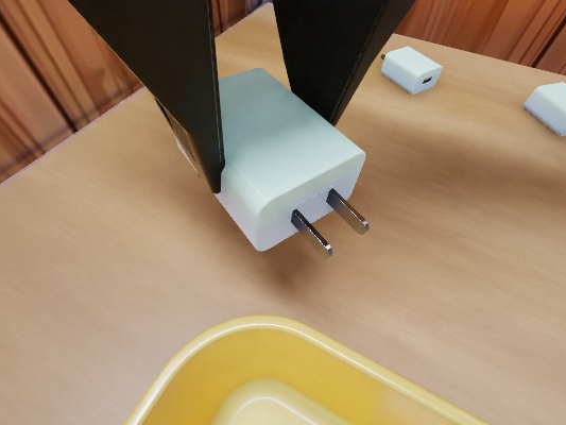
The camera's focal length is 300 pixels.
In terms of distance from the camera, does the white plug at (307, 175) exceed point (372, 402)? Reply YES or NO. NO
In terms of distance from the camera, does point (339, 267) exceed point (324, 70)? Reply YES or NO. YES
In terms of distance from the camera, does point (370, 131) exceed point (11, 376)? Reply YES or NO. YES
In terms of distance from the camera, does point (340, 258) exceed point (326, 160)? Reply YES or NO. YES
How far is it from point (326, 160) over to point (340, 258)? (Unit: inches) 5.2
